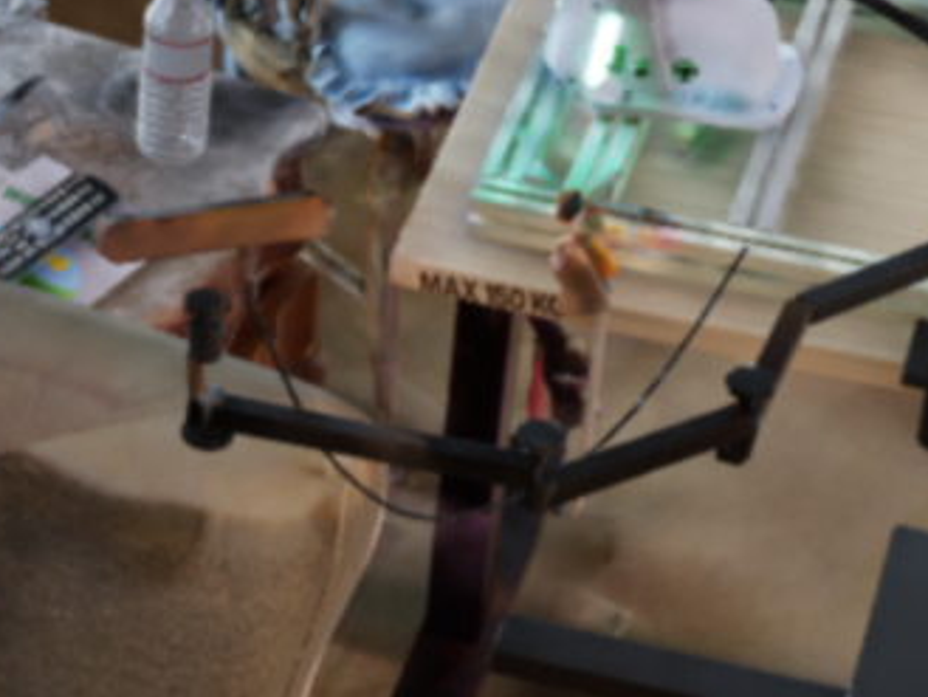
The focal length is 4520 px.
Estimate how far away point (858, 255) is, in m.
3.714
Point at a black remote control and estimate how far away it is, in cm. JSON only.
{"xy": [21, 246], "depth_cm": 394.7}
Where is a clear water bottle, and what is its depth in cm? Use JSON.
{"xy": [167, 15], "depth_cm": 406.8}
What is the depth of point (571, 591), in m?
4.521
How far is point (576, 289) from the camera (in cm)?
366.7
